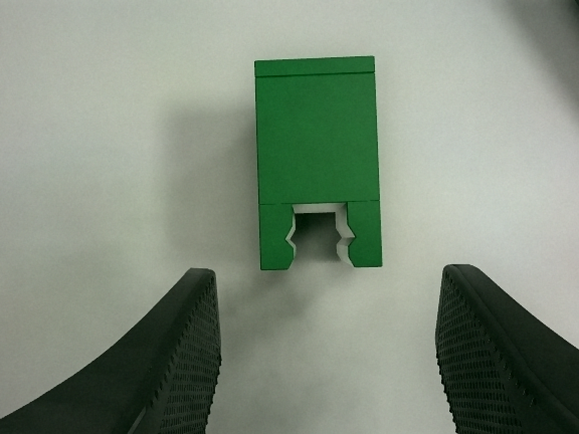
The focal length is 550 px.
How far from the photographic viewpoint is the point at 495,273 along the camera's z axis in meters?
0.169

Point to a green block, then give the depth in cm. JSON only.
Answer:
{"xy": [332, 169], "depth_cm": 12.7}

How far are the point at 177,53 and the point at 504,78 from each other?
0.336 ft

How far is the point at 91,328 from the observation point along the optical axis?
172 millimetres

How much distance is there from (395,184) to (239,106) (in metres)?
0.054

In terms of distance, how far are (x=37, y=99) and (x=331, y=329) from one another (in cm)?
11.8

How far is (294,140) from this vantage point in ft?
0.419

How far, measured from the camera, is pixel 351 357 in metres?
0.169

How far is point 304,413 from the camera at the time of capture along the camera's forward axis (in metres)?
0.169

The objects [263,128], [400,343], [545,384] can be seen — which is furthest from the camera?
[400,343]

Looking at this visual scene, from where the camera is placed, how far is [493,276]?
16.9 centimetres

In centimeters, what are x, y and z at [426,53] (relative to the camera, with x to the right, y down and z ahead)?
(4.3, -5.1, 17.3)

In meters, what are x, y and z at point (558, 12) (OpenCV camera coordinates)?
(0.084, -0.064, 0.172)

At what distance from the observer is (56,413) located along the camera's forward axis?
6.8cm

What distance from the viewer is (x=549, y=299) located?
16.9cm

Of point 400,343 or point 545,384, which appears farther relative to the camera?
point 400,343

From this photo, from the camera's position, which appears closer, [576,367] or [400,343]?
[576,367]

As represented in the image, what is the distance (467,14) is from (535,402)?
0.136m
